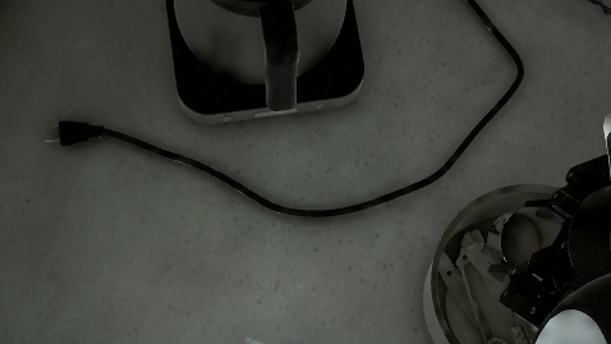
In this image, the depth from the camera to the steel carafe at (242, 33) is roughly eight hundred eighty-eight millimetres.
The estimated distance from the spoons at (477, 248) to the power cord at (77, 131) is three hundred eighty millimetres.
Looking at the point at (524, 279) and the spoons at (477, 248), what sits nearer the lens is the point at (524, 279).
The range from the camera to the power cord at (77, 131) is nine hundred ninety-one millimetres.
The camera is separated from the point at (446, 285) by nine hundred eighty-three millimetres.
